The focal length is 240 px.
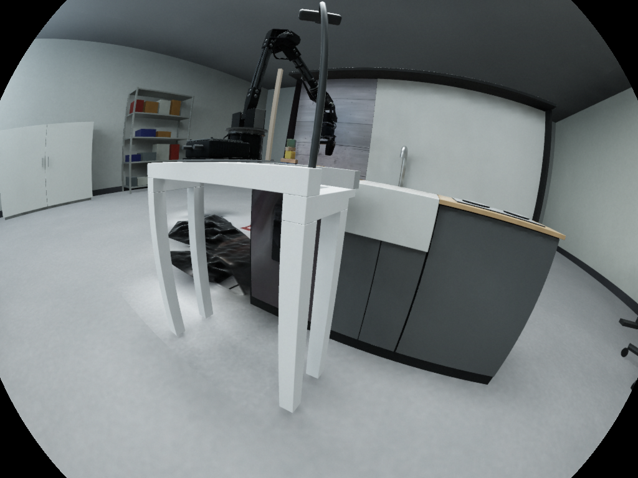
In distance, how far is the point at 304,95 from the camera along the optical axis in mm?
866

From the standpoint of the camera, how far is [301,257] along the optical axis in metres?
0.352

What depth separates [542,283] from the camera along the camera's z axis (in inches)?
17.62

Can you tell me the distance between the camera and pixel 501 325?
52.5 cm

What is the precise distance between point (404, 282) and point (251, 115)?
58.9 cm

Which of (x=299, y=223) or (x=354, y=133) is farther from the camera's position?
(x=354, y=133)

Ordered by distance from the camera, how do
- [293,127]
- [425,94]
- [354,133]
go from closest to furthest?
1. [425,94]
2. [354,133]
3. [293,127]

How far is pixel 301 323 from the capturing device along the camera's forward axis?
404 mm

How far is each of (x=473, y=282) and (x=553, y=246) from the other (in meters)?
0.261

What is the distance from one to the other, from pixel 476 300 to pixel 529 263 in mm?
184

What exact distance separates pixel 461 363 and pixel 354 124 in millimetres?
909

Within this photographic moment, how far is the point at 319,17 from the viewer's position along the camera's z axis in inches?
14.16

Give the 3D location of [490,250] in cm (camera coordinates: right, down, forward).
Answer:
(44.3, 3.0, 51.2)

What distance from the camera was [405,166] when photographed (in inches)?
29.32

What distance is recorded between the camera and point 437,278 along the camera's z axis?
594mm

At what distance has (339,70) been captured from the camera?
0.701 m

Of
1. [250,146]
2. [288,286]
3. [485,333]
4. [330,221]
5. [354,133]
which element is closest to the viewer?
[288,286]

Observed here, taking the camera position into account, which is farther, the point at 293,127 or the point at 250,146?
the point at 293,127

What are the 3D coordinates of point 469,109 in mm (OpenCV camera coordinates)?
(504, -433, 612)

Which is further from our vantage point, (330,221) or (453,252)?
(453,252)

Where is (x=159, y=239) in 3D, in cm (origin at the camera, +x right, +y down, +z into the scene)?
(-44.7, 0.1, 57.2)

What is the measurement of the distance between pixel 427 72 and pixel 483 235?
1.739 ft

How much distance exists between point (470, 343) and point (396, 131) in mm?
739
